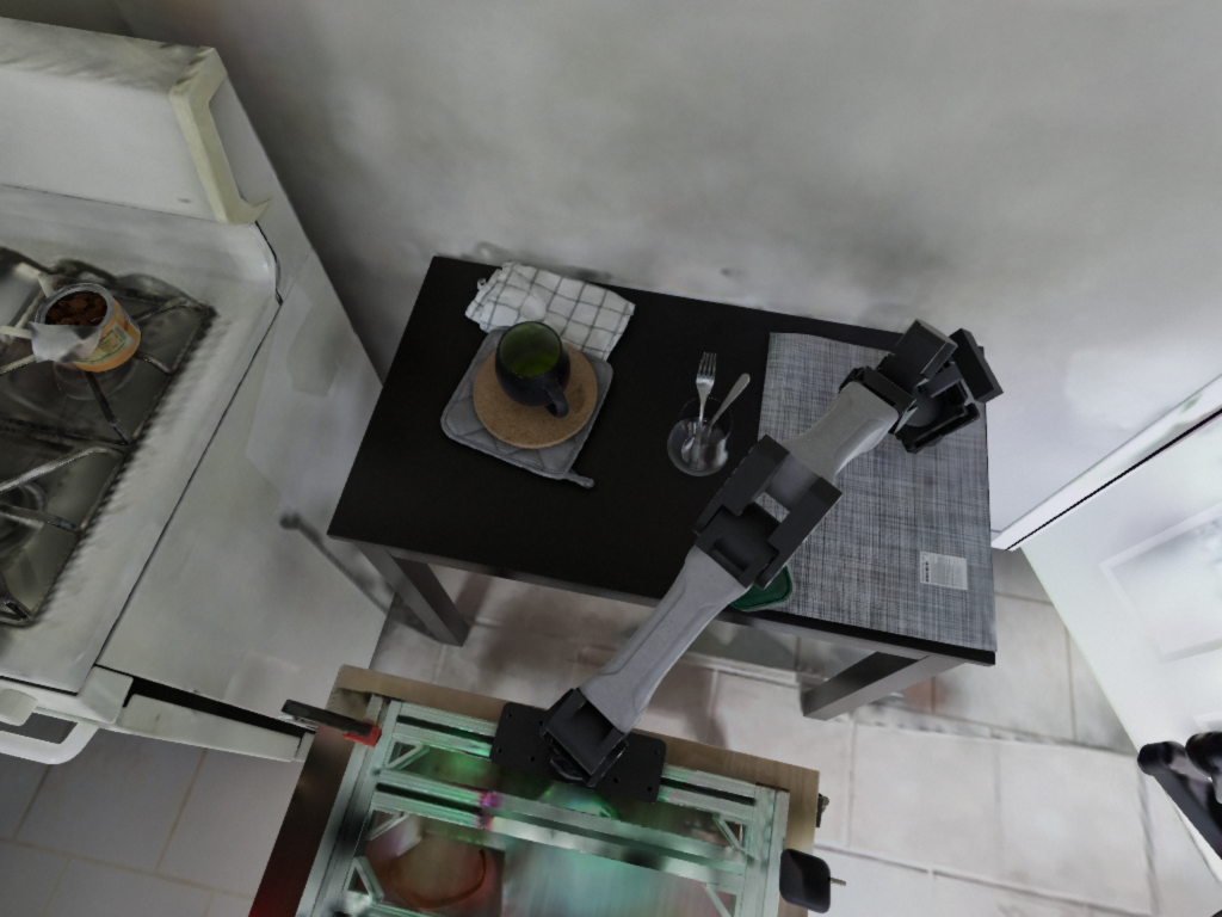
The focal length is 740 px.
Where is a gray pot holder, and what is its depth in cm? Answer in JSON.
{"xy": [559, 457], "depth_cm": 105.1}
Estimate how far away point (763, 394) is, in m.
1.11
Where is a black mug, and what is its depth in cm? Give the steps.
Location: (543, 381)
Edges: (532, 321), (532, 407)
Span in pixels = 407 - 321 = 86 px
Physical span ≈ 11.7 cm
Depth = focal length * physical span / span in pixels = 740 * 11.7 / 86 = 100.7 cm
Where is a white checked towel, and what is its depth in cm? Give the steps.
Location: (510, 288)
Edges: (479, 291), (625, 329)
Span in pixels = sqrt((625 - 479)^2 + (329 - 291)^2) = 151 px
Physical span ≈ 23.0 cm
Depth = focal length * physical span / span in pixels = 740 * 23.0 / 151 = 112.7 cm
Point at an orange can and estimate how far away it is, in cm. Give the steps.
Location: (99, 336)
Edges: (84, 283), (84, 371)
Span in pixels = 371 - 283 = 88 px
Physical span ≈ 10.2 cm
Depth = focal length * physical span / span in pixels = 740 * 10.2 / 88 = 85.8 cm
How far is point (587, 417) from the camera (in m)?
1.07
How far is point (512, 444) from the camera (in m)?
1.06
